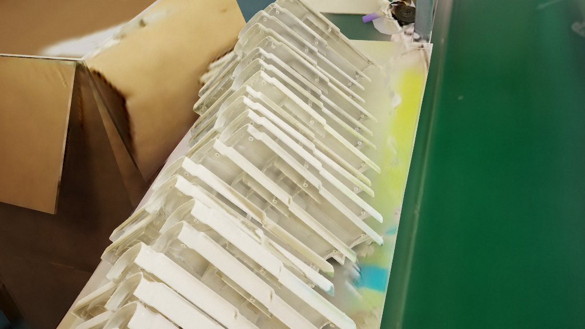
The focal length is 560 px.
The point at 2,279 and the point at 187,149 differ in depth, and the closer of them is the point at 187,149.
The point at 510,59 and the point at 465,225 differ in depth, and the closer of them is the point at 465,225.
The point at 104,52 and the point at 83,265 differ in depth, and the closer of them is the point at 104,52.
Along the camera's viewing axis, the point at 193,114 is 98 cm out.
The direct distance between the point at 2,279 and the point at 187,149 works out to 72 cm.
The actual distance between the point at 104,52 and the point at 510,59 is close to 74 cm.
